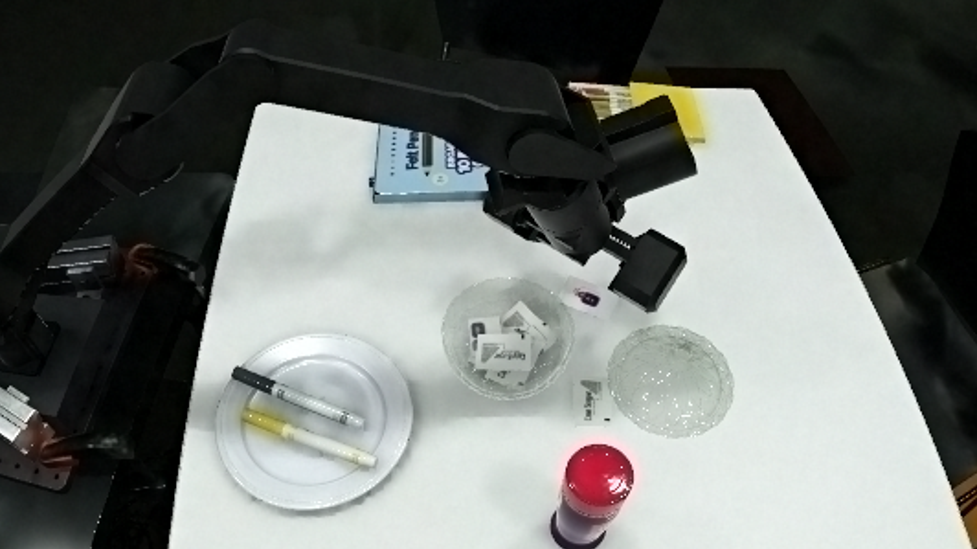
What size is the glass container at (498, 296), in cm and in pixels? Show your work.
True size: about 12.2 cm
Edge pixels: (443, 338), (574, 338)
Apparent size = 574 - 443 = 131 px
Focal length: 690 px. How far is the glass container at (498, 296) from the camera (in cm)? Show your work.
Distance from the camera = focal length * true size / apparent size = 690 * 12.2 / 131 = 64.3 cm
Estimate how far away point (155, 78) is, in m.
0.413
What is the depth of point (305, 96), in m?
0.407
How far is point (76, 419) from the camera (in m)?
0.588
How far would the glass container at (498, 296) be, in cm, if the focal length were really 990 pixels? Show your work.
Distance from the camera = focal length * true size / apparent size = 990 * 12.2 / 131 = 92.2 cm
